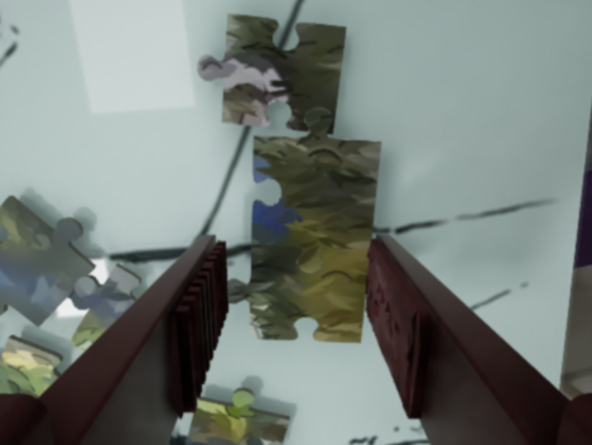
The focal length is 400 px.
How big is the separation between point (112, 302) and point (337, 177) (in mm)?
80

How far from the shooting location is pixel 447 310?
2.50 inches

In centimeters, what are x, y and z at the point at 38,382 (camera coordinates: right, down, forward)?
(-8.5, 5.3, 12.9)

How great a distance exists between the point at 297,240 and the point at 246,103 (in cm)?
4.1

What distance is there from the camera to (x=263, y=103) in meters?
0.109

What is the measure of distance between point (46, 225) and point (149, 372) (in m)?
0.084

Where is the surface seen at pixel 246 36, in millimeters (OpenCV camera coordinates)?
(-13, -49, 105)

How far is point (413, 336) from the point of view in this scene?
6.6 centimetres

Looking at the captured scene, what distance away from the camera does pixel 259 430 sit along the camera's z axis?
0.446ft

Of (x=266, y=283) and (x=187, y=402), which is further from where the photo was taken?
(x=266, y=283)

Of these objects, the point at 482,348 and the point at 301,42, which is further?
the point at 301,42

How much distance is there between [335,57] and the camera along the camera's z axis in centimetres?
10.7

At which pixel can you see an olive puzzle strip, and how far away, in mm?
(332, 225), 102 mm

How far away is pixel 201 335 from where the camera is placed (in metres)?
0.075

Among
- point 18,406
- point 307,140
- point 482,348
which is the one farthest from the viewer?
point 307,140

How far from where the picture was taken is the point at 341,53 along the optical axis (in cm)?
10.7

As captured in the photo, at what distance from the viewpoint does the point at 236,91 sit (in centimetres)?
10.9
